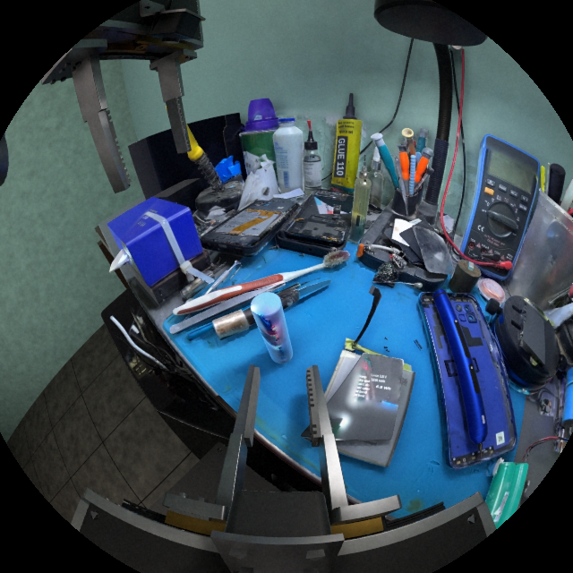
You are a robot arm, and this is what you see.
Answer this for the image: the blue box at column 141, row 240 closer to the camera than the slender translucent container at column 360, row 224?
yes
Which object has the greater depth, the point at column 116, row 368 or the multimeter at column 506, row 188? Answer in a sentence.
Seen from the camera, of the point at column 116, row 368 and the multimeter at column 506, row 188 the further one is the point at column 116, row 368.
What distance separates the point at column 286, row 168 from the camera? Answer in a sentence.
Relative to the camera, the point at column 286, row 168 sits at a depth of 14.5 inches.
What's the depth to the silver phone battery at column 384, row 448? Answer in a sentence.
The estimated depth of the silver phone battery at column 384, row 448 from the camera is 4.4 inches.
